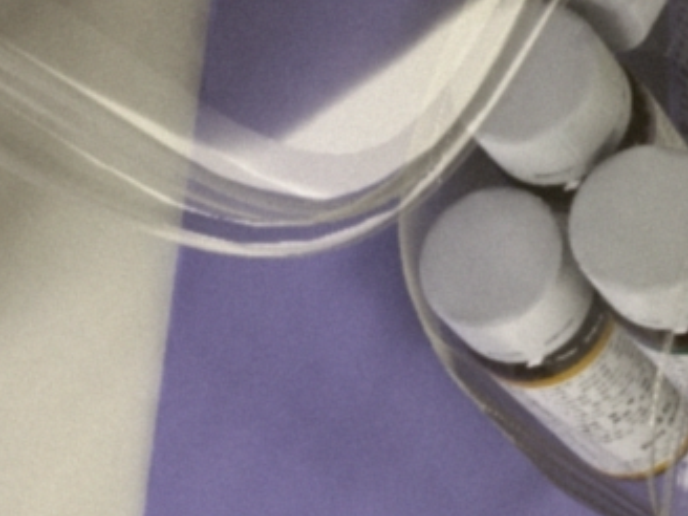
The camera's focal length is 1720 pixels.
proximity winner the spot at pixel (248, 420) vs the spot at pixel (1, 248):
the spot at pixel (1, 248)
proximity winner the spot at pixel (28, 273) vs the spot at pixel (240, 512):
the spot at pixel (28, 273)
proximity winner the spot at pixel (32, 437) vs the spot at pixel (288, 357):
the spot at pixel (32, 437)
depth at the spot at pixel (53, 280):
18.7 cm
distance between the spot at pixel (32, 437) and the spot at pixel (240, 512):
4.5 cm
